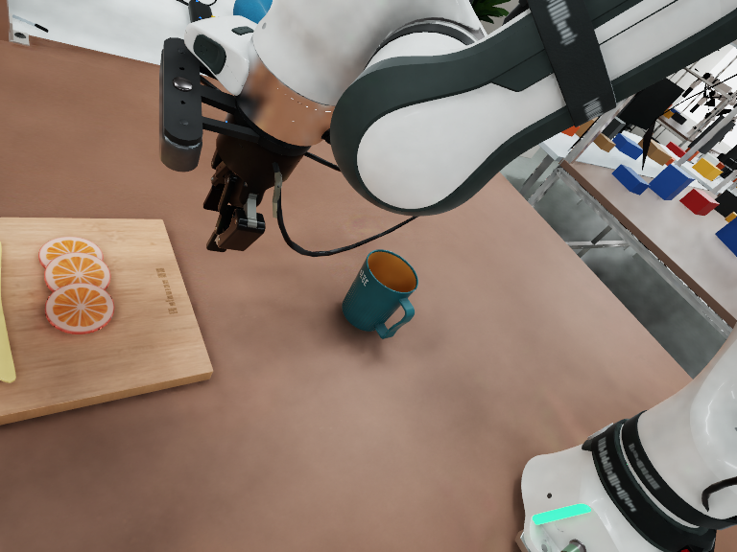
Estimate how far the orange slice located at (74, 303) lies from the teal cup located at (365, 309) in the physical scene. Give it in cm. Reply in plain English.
33cm
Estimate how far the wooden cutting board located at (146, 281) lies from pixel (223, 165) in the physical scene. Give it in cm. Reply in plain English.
17cm
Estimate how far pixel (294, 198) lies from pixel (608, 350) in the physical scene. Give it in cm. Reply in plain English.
73cm
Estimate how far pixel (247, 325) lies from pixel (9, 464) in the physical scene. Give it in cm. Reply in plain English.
25cm
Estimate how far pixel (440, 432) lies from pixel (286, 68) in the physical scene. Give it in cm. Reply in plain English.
46cm
